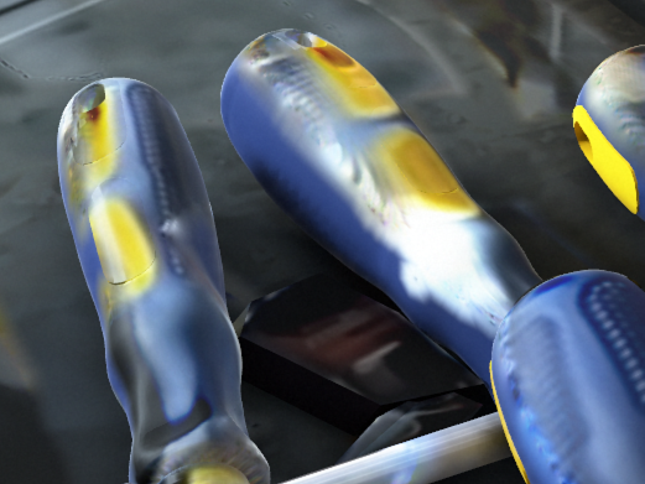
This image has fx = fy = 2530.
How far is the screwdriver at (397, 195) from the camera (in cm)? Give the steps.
Real size ~ 2.4 cm
Edges: (336, 257), (440, 154)
Apparent size = sqrt((440 - 336)**2 + (257 - 154)**2) = 146 px
Distance from the camera = focal length * real size / apparent size = 2530 * 2.4 / 146 = 41.6 cm
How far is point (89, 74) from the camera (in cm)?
47.5
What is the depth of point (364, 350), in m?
0.397
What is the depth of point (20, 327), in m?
0.415
